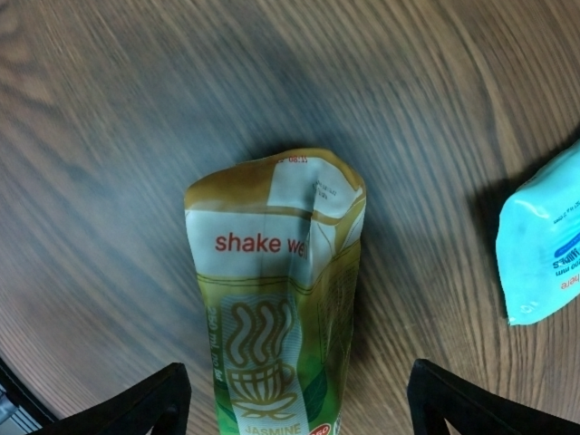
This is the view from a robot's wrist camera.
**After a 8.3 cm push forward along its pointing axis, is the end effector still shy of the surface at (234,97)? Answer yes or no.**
no

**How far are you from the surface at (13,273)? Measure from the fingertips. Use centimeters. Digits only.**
17.5

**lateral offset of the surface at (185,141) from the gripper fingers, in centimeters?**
left: 4.3

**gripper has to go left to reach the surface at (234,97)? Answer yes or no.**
yes

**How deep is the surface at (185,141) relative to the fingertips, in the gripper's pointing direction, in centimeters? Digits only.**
3.8

